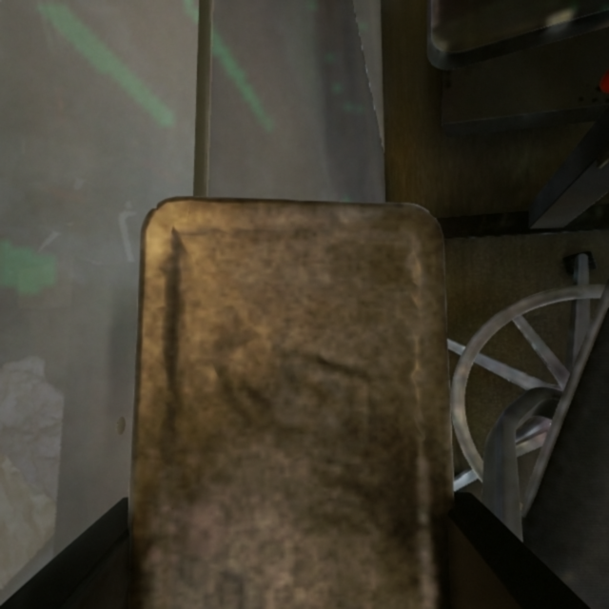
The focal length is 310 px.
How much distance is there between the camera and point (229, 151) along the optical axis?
0.546 ft

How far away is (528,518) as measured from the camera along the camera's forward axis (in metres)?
0.220

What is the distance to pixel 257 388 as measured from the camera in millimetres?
48

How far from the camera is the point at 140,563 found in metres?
0.044

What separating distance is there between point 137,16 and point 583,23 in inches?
10.61

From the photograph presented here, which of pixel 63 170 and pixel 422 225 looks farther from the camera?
pixel 63 170

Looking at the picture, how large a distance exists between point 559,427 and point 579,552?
7.4 centimetres

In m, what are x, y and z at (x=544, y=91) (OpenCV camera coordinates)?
(0.591, -0.523, 0.759)

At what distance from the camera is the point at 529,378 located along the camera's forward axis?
2.327 feet

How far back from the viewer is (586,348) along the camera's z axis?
218 millimetres

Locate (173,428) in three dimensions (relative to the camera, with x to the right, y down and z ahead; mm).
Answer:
(-20, 19, 46)

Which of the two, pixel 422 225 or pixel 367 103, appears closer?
pixel 422 225

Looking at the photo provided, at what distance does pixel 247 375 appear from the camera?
0.048 m

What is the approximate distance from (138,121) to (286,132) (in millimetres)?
153

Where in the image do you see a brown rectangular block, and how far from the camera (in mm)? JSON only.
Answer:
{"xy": [258, 300], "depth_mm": 49}

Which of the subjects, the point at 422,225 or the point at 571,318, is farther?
the point at 571,318

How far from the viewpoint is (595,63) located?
0.727 m

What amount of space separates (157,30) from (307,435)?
6.37 inches
